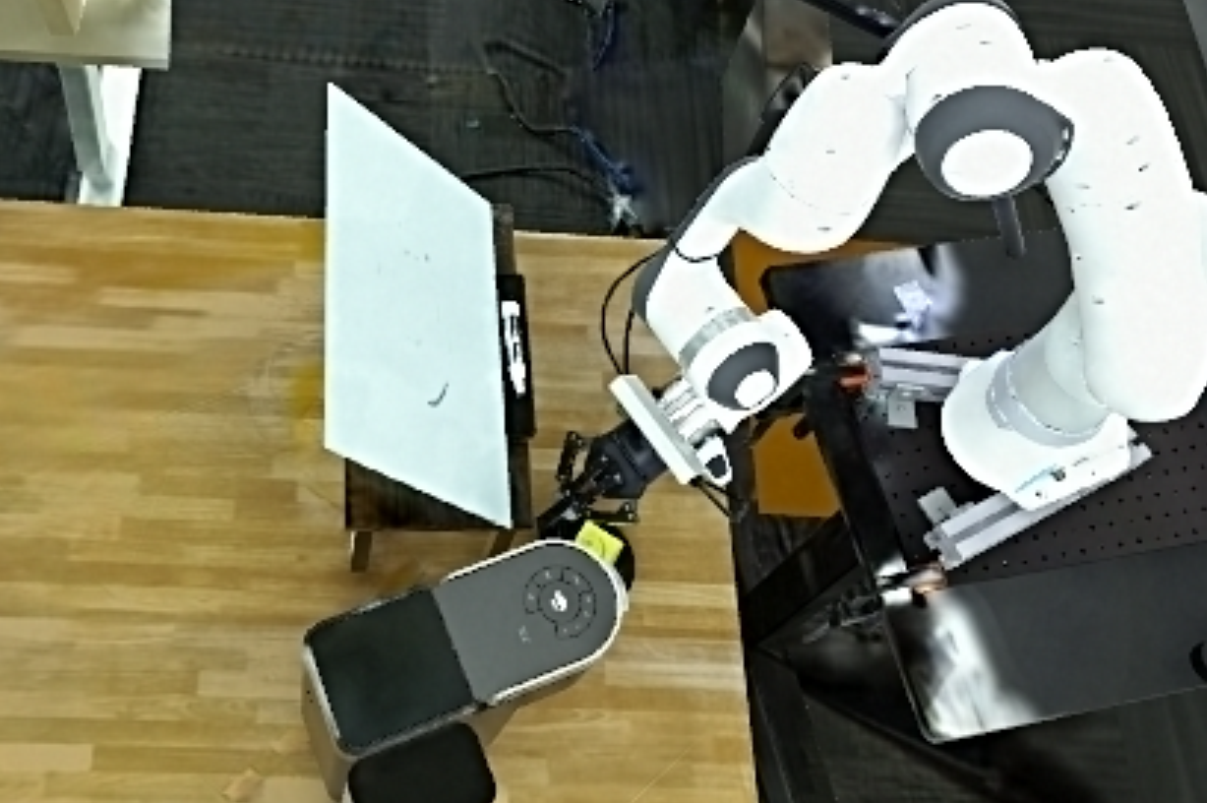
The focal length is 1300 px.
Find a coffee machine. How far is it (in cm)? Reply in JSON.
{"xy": [579, 600], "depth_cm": 120.9}
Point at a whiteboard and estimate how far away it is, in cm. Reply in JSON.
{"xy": [402, 231], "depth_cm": 135.3}
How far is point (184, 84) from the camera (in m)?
2.745
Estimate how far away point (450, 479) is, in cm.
127.6
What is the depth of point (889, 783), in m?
2.174
